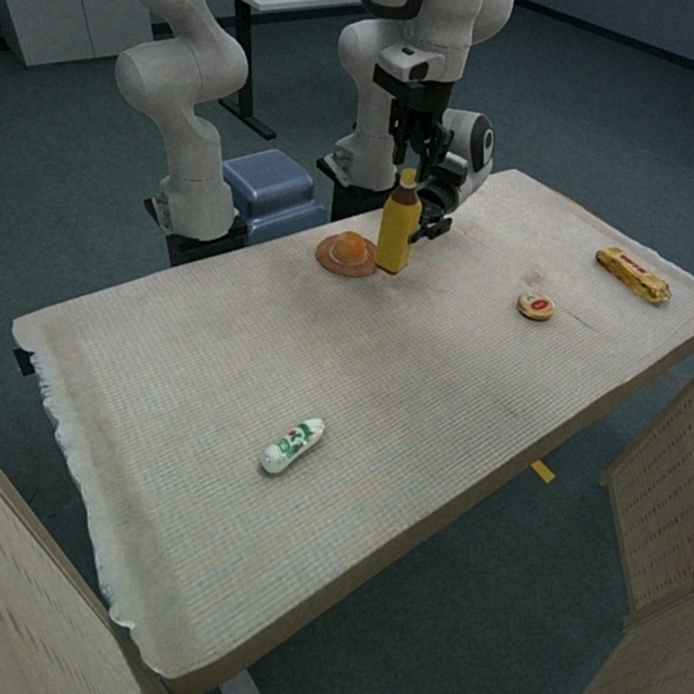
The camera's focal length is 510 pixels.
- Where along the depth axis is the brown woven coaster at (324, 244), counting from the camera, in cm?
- The camera is 121.9 centimetres from the brown woven coaster at (324, 244).
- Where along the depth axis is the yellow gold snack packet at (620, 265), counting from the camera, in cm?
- The camera is 123.9 centimetres from the yellow gold snack packet at (620, 265).
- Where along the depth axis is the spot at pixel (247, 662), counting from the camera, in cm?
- The camera is 71.8 centimetres from the spot at pixel (247, 662).
